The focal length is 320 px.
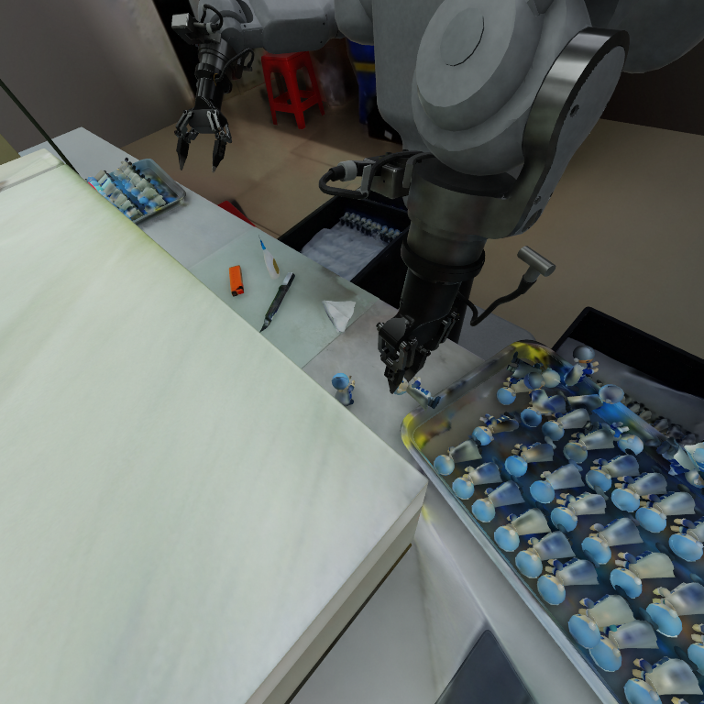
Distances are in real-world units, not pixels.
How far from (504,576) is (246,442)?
0.319 m

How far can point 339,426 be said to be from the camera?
0.174 meters

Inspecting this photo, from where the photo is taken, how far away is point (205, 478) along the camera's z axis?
0.166 meters

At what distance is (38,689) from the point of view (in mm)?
126

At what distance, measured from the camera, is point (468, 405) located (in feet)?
1.504

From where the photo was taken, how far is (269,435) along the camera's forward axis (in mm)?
175

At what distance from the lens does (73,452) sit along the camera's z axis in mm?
184

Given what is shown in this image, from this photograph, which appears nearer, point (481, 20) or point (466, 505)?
point (481, 20)

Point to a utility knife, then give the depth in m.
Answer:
(269, 313), 0.603 m

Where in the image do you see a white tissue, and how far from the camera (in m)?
[338, 318], 0.577 m

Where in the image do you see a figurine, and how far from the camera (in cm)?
(433,402), 38.4 cm

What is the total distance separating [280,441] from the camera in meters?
0.173

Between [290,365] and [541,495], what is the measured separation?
0.331 metres

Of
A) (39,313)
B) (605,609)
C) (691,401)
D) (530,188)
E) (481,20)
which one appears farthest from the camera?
(691,401)

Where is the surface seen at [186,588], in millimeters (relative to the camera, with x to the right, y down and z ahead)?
(-72, 102, 140)

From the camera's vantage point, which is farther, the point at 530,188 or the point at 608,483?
the point at 608,483

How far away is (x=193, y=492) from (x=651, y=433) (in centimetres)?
49.6

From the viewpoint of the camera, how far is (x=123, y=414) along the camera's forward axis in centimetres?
19.4

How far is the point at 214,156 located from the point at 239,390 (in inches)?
26.56

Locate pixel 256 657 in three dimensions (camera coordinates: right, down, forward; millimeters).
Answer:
(-37, 117, 124)
